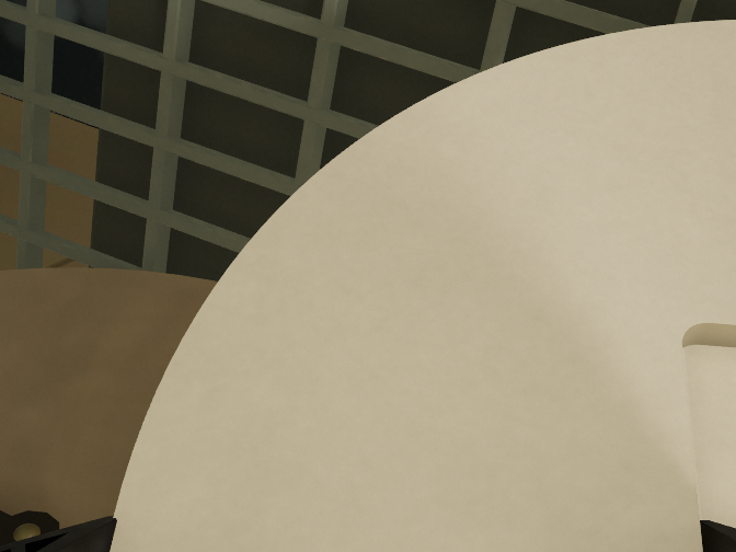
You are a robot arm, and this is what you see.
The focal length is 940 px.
Input: I wonder if pixel (427, 490) is further away from the camera than pixel (715, 246). Answer yes or no.
Output: No
Input: Now find how far pixel (666, 122) is from pixel (715, 246).
Output: 2.7 cm
Input: quick q: pixel (140, 138) farther from cam than pixel (666, 122)? Answer yes or no.
Output: Yes
Input: closer to camera: pixel (263, 499) or pixel (152, 66)?
Output: Pixel (263, 499)
